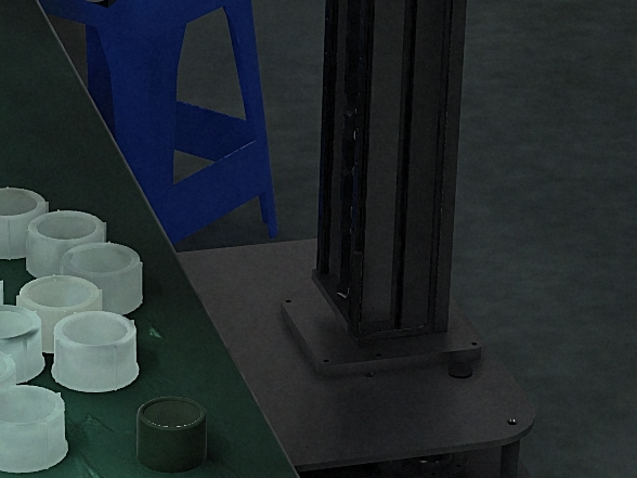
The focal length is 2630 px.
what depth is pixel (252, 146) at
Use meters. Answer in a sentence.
By my estimate, pixel (252, 146) is 3.93 meters from the camera.

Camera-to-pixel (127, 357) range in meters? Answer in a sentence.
Looking through the camera, pixel (127, 357) is about 2.00 meters away.

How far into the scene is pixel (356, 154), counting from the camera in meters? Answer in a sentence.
The distance from the camera to pixel (356, 154) is 2.80 meters.

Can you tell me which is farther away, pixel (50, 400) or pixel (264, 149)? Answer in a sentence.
Comparing how far pixel (50, 400) and pixel (264, 149) are from the camera, the farther is pixel (264, 149).

